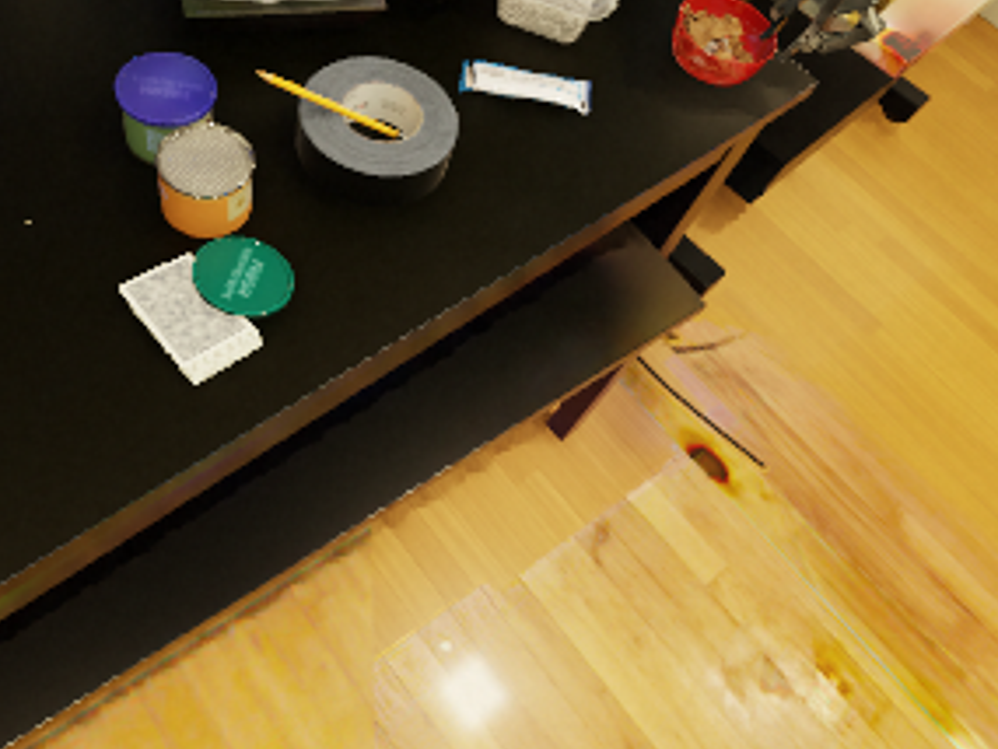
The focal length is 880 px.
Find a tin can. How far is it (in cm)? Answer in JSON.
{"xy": [222, 183], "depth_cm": 75.7}
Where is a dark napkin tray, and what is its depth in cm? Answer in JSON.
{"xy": [250, 12], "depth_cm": 89.3}
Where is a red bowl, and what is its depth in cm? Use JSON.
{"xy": [754, 22], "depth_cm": 104.4}
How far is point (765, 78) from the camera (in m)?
1.048
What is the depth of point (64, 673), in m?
0.856
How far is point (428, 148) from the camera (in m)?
0.833
